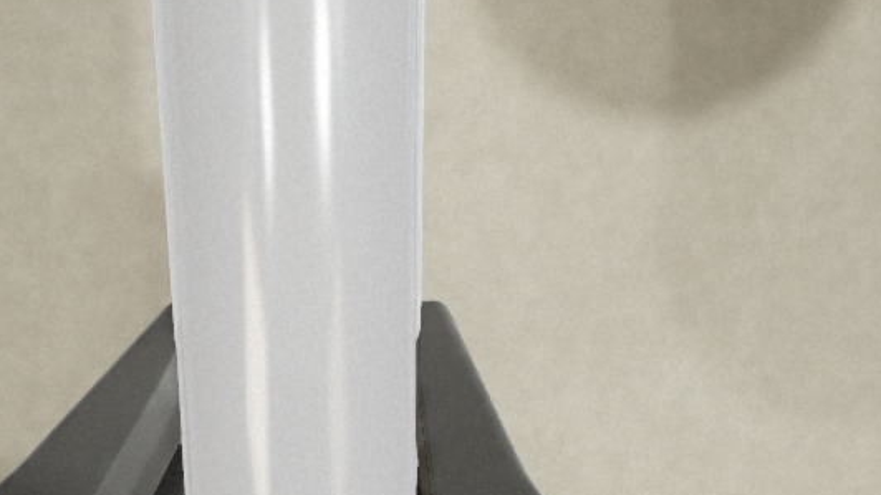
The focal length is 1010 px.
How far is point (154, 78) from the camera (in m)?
0.180
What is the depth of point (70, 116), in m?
0.181
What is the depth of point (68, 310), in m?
0.189
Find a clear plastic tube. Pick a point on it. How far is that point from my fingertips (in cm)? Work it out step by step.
Where the fingertips would meet: at (311, 339), depth ≈ 11.2 cm
Clear plastic tube: at (317, 5), depth ≈ 8.3 cm
Ahead = object depth - fingertip depth = 8.3 - 11.2 = -2.9 cm
Right of the fingertips ≈ 0.3 cm
Down from the fingertips ≈ -3.0 cm
Straight-line distance = √(ahead² + right² + down²) = √((-2.9)² + 0.3² + (-3.0)²) = 4.2 cm
